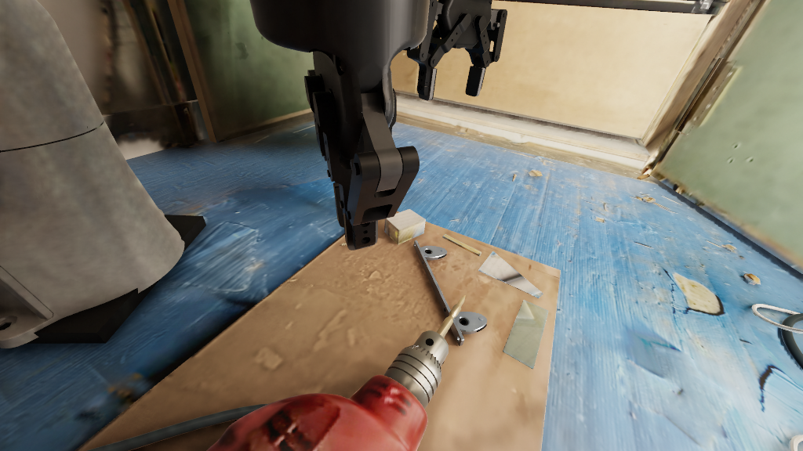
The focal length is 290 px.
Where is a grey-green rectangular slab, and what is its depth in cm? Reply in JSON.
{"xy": [527, 330], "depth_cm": 25.9}
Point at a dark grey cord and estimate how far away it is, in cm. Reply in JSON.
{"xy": [216, 417], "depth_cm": 17.9}
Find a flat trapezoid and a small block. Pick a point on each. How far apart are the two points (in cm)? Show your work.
Flat trapezoid: pixel (494, 268), depth ≈ 32.2 cm
Small block: pixel (400, 225), depth ≈ 34.0 cm
Offset across the image ≈ 11.6 cm
Depth offset = 34.0 - 32.2 = 1.8 cm
Straight-line distance = √(offset across the image² + depth offset²) = √(11.6² + 1.8²) = 11.7 cm
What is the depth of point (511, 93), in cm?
78.4
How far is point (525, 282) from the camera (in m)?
0.309
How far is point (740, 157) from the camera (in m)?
0.472
